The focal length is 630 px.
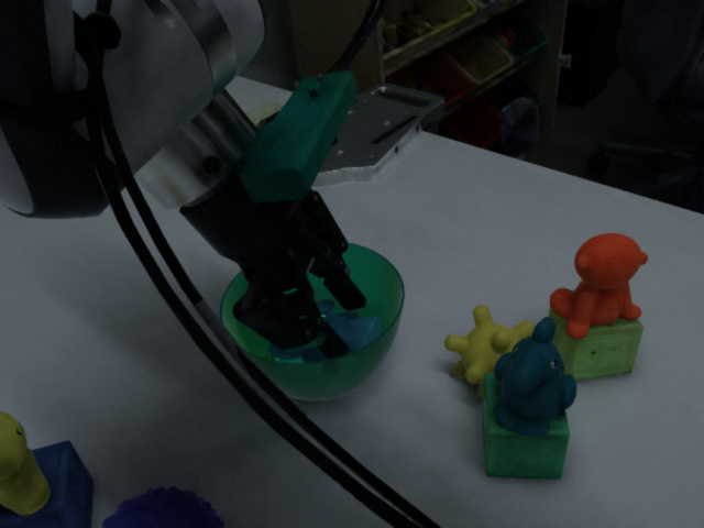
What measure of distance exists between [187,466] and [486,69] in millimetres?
1662

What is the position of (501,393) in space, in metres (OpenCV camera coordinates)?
(0.108, 0.093, 0.459)

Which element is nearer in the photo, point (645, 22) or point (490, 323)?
point (490, 323)

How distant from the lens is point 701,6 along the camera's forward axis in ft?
4.325

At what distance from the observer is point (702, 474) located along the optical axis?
452 millimetres

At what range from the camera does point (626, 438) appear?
0.481m

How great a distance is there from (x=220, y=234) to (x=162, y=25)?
0.176m

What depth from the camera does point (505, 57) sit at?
1.836m

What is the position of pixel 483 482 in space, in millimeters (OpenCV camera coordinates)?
(96, 159, 464)

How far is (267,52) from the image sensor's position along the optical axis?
1.662 meters

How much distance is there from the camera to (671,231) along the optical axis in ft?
2.204

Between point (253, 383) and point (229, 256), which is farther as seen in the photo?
point (253, 383)

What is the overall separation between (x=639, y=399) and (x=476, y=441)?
0.137 metres

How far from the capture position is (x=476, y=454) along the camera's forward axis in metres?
0.482

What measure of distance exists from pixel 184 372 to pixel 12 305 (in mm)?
239

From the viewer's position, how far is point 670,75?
1.454m

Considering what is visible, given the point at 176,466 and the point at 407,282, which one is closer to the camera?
the point at 176,466
